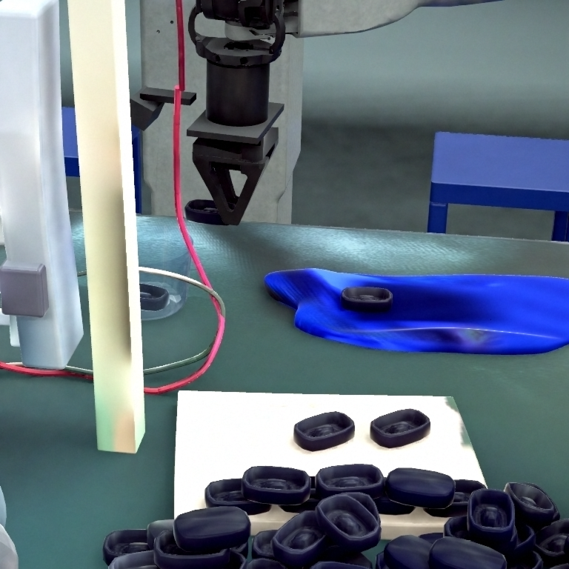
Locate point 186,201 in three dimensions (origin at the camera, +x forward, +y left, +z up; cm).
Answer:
(171.6, 12.6, 10.7)

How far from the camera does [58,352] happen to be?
1026mm

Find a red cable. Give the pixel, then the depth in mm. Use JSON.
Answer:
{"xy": [177, 177], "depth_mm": 1097}

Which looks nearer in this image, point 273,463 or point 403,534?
point 403,534

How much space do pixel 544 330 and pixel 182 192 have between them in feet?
1.994

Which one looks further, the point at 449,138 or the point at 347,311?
the point at 449,138

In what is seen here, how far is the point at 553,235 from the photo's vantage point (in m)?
2.740

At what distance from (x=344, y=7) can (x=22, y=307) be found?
40.5 centimetres

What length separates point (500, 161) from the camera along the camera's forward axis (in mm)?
2556

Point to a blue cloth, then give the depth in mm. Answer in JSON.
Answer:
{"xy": [501, 330], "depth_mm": 1259}

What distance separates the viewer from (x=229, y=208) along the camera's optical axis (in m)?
1.247

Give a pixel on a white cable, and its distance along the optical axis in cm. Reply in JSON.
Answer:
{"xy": [211, 293], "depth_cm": 115.3}

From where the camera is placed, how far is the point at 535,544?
37.44 inches

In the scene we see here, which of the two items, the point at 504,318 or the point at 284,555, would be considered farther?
the point at 504,318

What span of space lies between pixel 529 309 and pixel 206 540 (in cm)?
54.1

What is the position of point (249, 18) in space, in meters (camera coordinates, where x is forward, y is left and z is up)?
(1.163, 0.031, 0.231)

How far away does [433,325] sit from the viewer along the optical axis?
1.263 meters

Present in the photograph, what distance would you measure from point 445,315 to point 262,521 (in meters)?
0.386

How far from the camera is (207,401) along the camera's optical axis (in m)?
1.114

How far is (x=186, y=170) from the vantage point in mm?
1698
